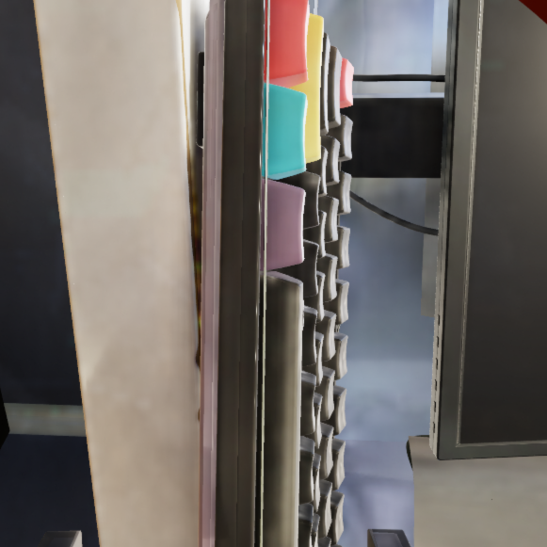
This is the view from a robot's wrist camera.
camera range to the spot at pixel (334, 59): 10.1 inches
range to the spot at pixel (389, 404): 44.5 inches
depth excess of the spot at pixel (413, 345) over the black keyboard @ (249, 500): 35.0 inches
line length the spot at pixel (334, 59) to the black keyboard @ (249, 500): 5.4 inches
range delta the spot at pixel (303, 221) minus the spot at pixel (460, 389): -20.6 inches
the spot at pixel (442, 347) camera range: 28.8 inches
